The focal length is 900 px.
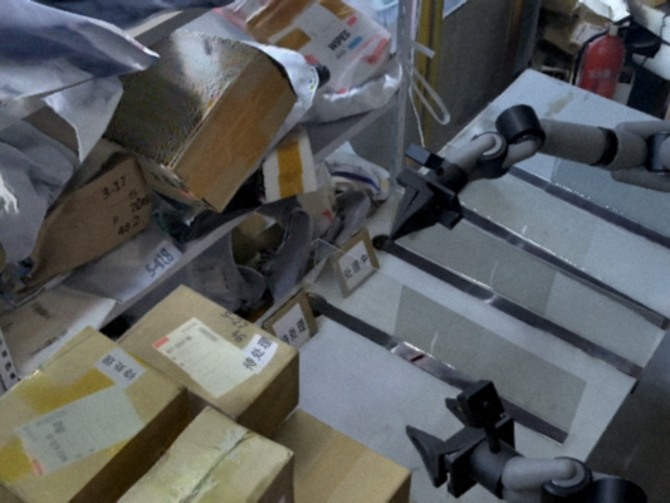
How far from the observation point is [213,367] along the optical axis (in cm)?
114.9

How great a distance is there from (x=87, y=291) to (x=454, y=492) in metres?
0.689

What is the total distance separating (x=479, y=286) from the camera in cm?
171.0

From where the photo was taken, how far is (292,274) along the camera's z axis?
1.756 meters

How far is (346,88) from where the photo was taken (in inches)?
67.36

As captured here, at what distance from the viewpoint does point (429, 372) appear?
1.565 metres

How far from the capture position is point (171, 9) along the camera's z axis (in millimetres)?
1198

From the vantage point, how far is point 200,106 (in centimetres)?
135.6

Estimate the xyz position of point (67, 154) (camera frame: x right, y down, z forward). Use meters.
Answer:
(-0.415, -0.151, 1.387)

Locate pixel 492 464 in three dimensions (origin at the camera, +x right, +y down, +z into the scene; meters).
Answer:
(0.179, 0.243, 1.022)

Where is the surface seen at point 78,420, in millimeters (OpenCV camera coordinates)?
(-287, 189, 1002)

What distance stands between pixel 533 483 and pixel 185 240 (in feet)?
2.368

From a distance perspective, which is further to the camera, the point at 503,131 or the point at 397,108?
the point at 397,108

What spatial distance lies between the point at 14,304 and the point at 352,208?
78.0 cm

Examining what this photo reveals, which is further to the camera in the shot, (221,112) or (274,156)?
(274,156)

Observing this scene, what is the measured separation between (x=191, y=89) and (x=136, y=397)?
0.551 meters

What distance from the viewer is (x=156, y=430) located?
1031 millimetres

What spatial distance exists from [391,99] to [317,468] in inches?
35.05

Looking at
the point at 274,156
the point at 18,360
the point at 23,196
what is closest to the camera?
the point at 23,196

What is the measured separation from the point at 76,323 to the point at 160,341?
10.24 inches

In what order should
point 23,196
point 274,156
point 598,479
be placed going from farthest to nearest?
point 274,156 → point 23,196 → point 598,479

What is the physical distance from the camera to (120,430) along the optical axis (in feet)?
3.276

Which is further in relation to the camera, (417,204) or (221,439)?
(417,204)
